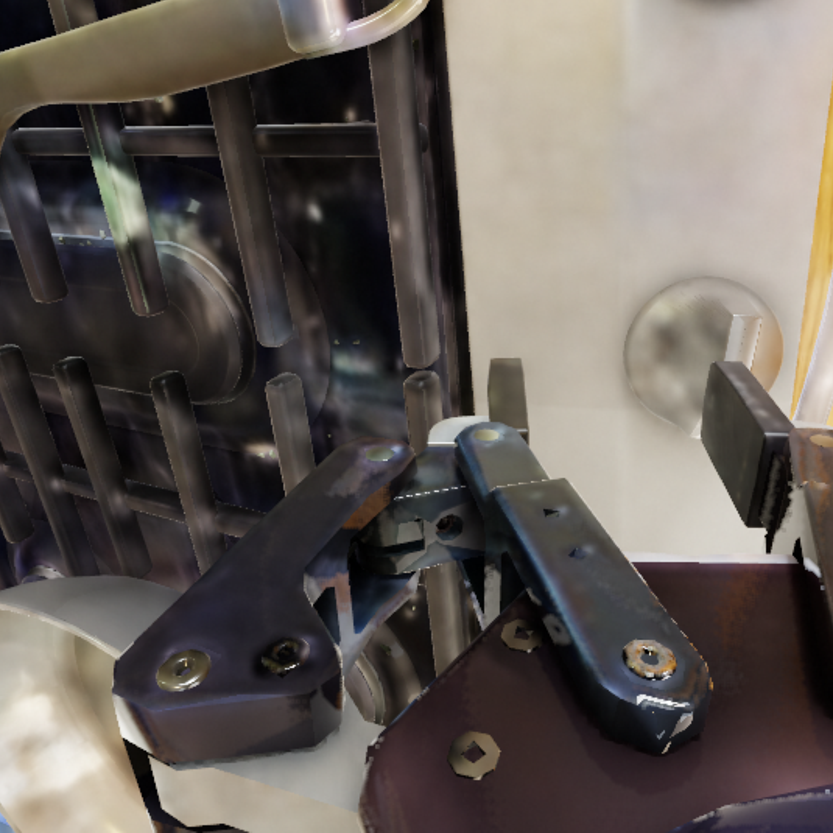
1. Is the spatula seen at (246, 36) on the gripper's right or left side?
The answer is left.
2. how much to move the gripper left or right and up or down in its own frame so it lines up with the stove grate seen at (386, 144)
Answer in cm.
It's 5.8 cm left and 5.2 cm up in the gripper's frame.
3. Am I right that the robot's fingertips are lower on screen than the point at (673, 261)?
Yes.
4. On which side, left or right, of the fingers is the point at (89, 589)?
Left for the point at (89, 589).
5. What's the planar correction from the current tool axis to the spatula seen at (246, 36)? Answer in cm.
Aligning the claw with the spatula seen at (246, 36) in the gripper's frame takes 9.5 cm left and 8.0 cm up.
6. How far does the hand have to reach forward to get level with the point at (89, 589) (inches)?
3.5 in ahead.
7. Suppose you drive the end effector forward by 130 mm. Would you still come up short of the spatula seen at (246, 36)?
no
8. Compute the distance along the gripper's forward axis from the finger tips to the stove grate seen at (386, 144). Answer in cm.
5.7 cm forward.
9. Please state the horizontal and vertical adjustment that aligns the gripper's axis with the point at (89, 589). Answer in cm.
To line the gripper up with the point at (89, 589) in its own frame, it should move 20.2 cm left and 13.3 cm down.
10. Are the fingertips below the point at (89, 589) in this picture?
No.
